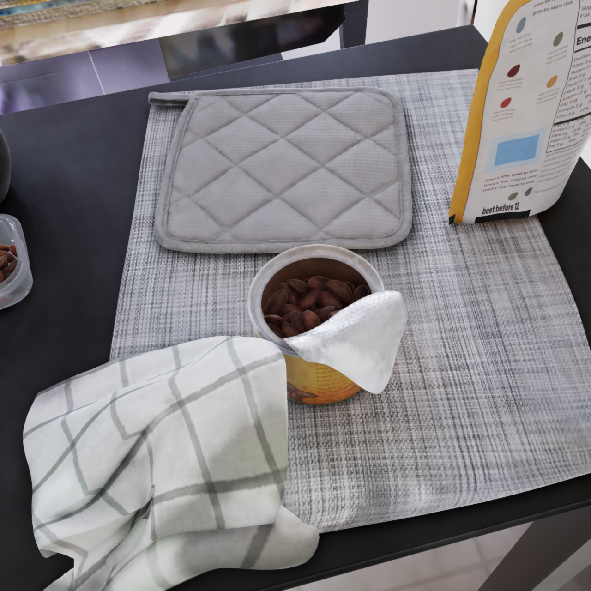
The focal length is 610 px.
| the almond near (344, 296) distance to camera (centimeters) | 40.1 |
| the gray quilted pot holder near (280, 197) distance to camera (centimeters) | 50.6 |
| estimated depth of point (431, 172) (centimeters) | 52.6 |
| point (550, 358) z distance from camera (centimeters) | 40.9 |
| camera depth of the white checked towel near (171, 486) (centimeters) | 31.0 |
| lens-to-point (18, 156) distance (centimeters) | 57.7 |
